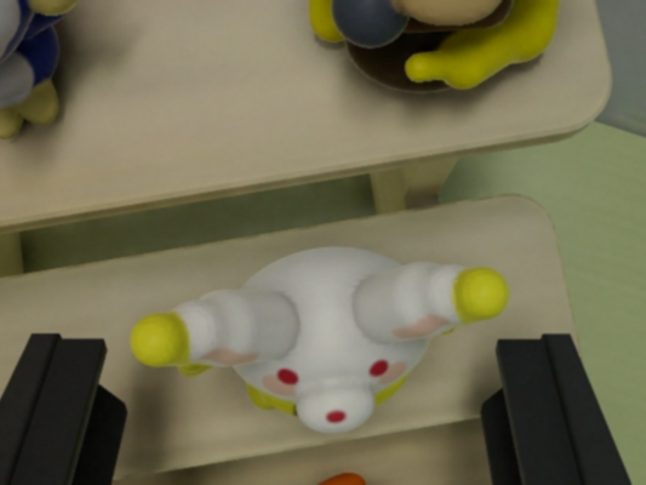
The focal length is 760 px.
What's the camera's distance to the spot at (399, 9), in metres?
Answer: 0.104 metres.
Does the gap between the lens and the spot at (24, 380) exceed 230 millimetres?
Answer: No.
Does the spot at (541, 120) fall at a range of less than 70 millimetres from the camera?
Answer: No.
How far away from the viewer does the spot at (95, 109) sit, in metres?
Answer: 0.136 metres.
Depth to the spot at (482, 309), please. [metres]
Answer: 0.106 metres.
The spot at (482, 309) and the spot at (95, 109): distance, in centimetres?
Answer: 7.8 centimetres.
